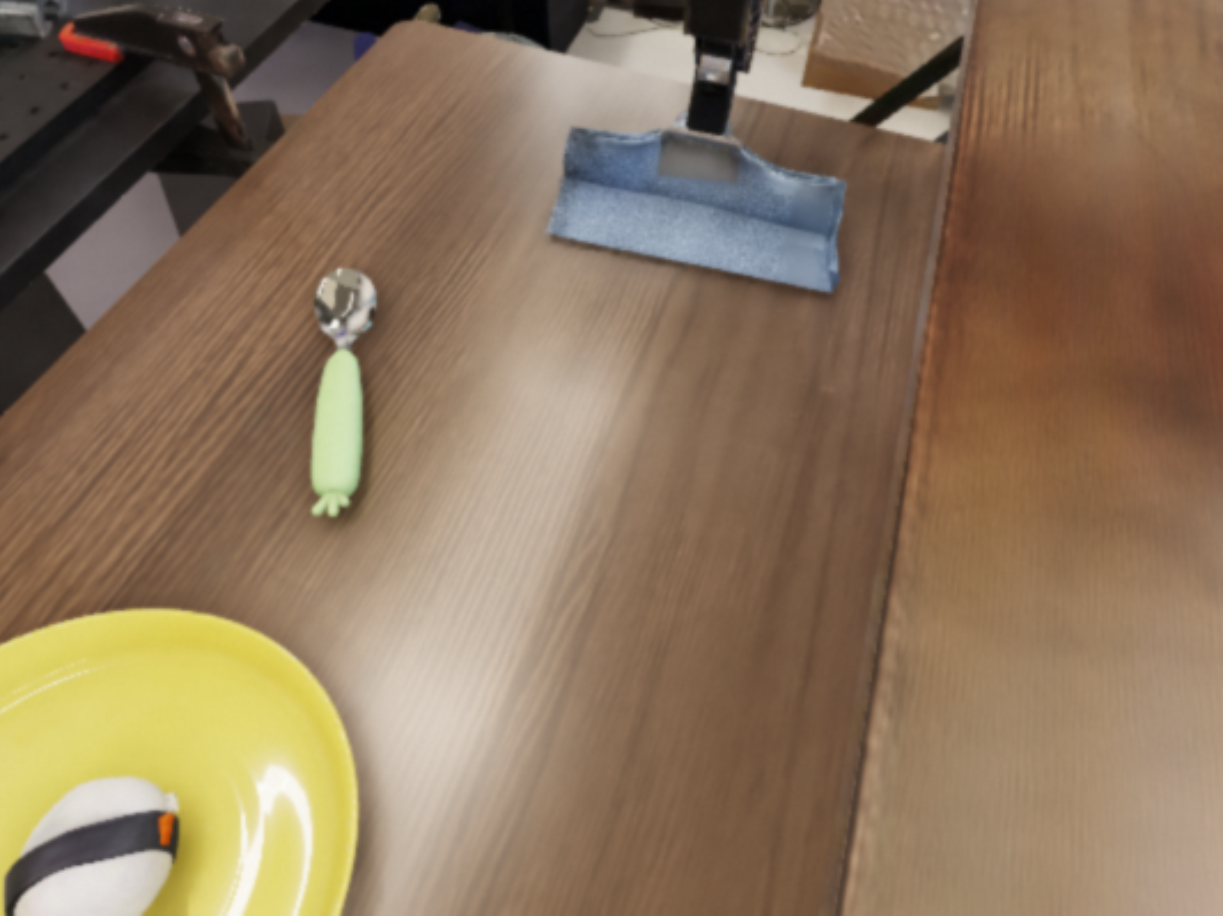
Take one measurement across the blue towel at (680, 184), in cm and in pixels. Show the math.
Actual size ≈ 16.9 cm
Opposite edges: (562, 160), (841, 218)
Size in pixels = sqrt((841 - 562)^2 + (218 - 160)^2) = 285 px
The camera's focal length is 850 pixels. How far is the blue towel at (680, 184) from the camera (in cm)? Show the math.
Distance = focal length * actual size / size in pixels = 850 * 16.9 / 285 = 50.4 cm
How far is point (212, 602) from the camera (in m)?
0.357
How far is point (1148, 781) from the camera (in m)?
0.215
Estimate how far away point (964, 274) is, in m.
0.320
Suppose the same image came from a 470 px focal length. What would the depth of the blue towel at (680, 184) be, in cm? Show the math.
Distance = focal length * actual size / size in pixels = 470 * 16.9 / 285 = 27.9 cm
